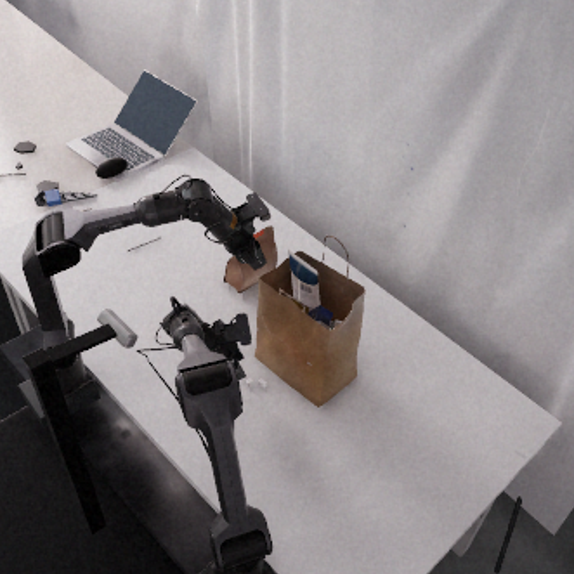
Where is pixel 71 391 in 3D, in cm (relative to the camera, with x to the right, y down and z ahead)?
(-46.1, 22.5, 152.1)

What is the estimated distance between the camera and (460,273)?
170.6 centimetres

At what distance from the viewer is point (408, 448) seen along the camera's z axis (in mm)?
1473

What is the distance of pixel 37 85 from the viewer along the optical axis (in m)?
2.410

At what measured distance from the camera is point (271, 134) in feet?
6.896

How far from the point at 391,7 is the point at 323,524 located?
110.7cm

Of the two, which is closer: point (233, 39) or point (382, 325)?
point (382, 325)

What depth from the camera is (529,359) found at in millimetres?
1653

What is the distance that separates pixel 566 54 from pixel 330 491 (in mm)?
958

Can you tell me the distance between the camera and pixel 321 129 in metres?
1.895

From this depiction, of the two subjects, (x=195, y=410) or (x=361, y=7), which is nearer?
(x=195, y=410)

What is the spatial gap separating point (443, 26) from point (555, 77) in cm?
28.7

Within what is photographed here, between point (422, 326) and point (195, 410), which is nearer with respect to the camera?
point (195, 410)

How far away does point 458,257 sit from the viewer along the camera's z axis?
5.519ft

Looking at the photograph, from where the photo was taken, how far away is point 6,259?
5.990ft

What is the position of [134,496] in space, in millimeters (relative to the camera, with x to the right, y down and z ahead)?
(-305, 424, 1410)

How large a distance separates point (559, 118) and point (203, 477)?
3.283 feet
